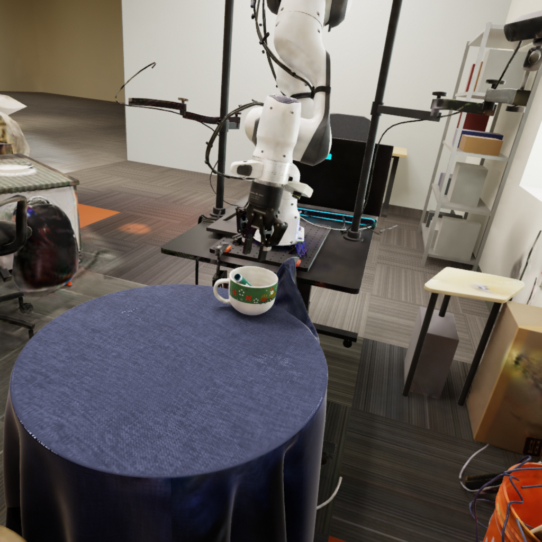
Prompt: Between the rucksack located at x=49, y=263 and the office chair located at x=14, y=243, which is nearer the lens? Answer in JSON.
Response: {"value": "office chair"}

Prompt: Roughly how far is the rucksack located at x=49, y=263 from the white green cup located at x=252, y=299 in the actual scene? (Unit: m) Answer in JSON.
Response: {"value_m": 1.88}

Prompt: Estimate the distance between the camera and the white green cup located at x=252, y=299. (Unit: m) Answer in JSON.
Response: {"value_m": 0.97}

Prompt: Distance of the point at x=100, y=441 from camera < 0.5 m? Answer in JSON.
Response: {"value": false}

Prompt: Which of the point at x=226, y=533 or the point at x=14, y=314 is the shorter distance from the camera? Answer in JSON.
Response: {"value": "point at x=226, y=533"}

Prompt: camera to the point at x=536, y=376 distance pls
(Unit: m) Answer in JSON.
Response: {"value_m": 1.54}

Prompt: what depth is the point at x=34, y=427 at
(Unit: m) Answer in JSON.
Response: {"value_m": 0.64}

